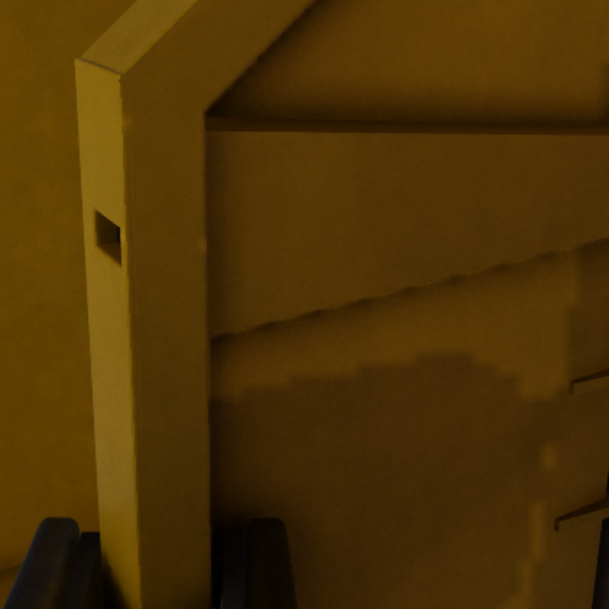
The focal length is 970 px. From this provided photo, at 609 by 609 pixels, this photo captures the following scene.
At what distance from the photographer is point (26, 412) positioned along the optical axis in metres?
0.192

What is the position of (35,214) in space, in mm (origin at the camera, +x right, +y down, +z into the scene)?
(-51, -17, 179)

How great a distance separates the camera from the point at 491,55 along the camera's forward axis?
0.335 feet

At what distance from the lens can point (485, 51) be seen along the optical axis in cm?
10.1

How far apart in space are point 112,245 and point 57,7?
0.331 feet

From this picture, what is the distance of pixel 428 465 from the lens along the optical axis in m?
0.117

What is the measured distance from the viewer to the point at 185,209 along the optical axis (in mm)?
78

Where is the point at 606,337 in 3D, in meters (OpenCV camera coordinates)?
(0.039, 0.004, 0.128)

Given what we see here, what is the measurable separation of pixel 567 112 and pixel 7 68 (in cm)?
10.2

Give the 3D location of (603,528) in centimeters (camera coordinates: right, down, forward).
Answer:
(4.4, 3.2, 14.8)

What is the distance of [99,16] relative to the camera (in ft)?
0.563

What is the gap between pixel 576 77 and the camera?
0.362 feet

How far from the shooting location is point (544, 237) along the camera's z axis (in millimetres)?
105

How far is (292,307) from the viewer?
0.292ft
